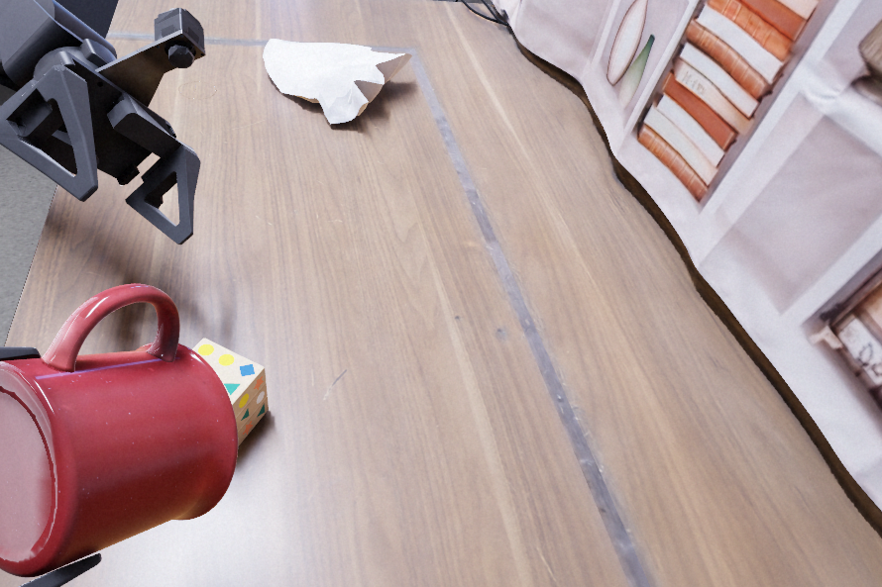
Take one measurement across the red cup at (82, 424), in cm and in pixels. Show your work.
Physical size ≈ 8.2 cm
Edge pixels: (52, 342), (125, 539)
Apparent size = √((125 - 52)² + (539 - 342)²) = 210 px
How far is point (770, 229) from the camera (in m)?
0.547
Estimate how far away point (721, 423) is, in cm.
53.1
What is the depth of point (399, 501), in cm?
44.7
